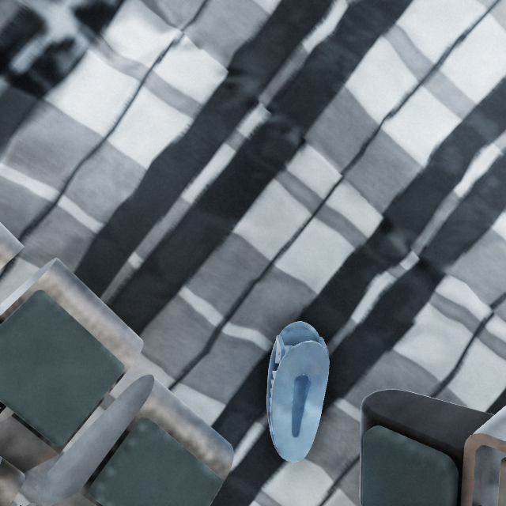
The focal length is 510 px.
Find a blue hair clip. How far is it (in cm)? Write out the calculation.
Location: (297, 371)
Opposite edges: (281, 457), (307, 324)
Size in the image = √((307 − 281)² + (457 − 324)²) = 136 px
Real size ≈ 3.7 cm
Depth = focal length × real size / size in the image = 510 × 3.7 / 136 = 13.9 cm
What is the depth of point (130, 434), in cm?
9.5
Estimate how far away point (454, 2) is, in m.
0.14
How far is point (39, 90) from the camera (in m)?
0.14
